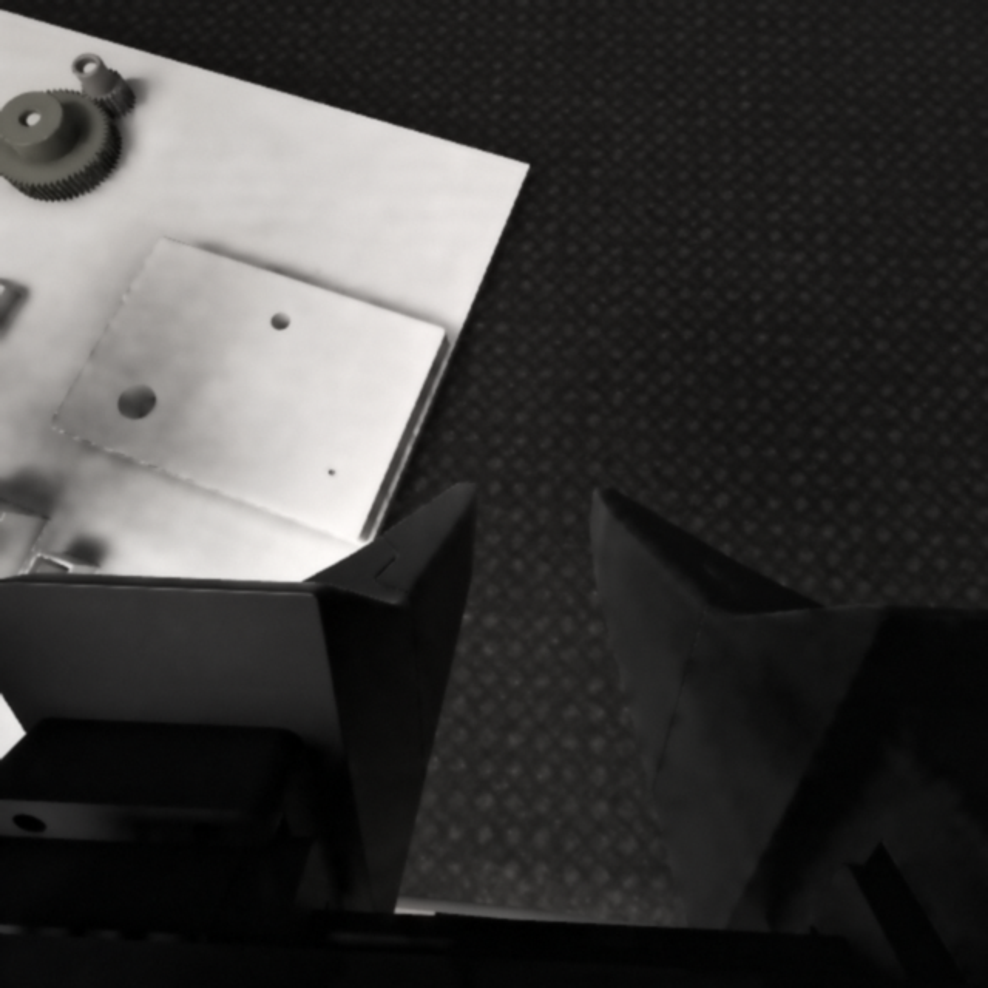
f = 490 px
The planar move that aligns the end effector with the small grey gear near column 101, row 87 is 22.3 cm to the left and 12.4 cm up.
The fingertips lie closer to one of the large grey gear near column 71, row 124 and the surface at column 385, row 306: the surface at column 385, row 306.
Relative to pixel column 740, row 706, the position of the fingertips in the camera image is higher.
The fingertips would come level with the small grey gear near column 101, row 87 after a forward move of 22.5 cm.
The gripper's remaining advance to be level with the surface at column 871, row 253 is 19.3 cm.
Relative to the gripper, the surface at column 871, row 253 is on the right.
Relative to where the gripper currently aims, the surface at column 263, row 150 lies 14.1 cm to the left and 9.6 cm up.
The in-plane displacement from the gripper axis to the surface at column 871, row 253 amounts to 18.1 cm to the right and 4.6 cm up.
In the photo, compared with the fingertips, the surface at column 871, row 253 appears higher.
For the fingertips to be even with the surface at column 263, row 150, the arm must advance 22.1 cm.
